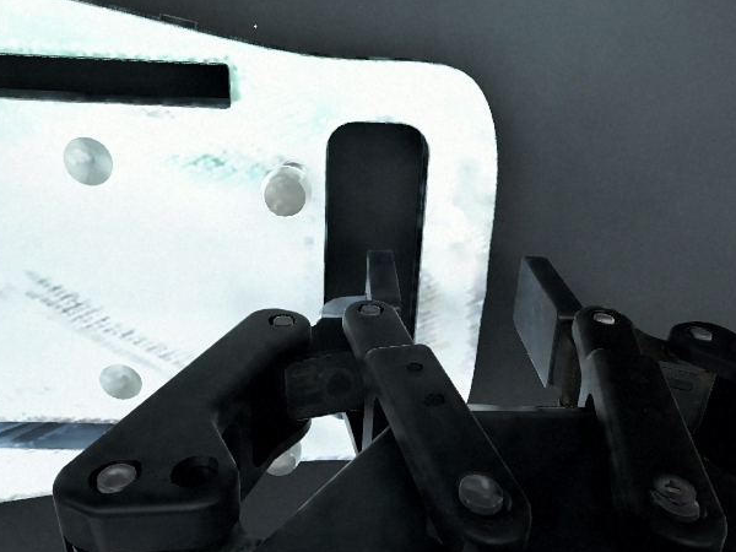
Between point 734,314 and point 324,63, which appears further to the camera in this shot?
point 734,314

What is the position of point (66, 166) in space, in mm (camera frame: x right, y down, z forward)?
(-81, -30, 157)

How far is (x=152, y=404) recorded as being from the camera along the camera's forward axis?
9.2 cm

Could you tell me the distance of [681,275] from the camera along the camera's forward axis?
7.70 inches

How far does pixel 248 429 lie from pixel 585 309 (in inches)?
3.00

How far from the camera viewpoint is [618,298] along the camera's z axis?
0.199 m

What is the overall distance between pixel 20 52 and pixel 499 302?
156 mm

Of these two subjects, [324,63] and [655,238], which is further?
[655,238]

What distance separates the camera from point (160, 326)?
176 millimetres

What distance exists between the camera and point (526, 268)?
0.530ft

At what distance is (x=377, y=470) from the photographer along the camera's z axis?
0.084 metres

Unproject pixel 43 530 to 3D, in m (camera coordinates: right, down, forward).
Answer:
(-0.129, 0.101, 0.233)

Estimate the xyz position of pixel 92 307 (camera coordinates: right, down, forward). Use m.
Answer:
(-0.082, 0.009, 0.173)

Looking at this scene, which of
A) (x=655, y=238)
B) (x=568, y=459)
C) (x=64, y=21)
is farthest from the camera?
(x=655, y=238)

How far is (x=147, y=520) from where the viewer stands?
0.241 ft

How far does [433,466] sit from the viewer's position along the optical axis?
7.5cm

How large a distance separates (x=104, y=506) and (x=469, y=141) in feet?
0.399

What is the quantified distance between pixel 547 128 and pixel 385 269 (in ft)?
0.230

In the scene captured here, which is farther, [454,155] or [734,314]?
[734,314]

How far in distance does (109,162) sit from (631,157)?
15.3 cm

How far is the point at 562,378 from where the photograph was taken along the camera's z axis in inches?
5.23

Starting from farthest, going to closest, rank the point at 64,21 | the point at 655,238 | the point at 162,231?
the point at 655,238 → the point at 162,231 → the point at 64,21

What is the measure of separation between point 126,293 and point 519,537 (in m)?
0.140
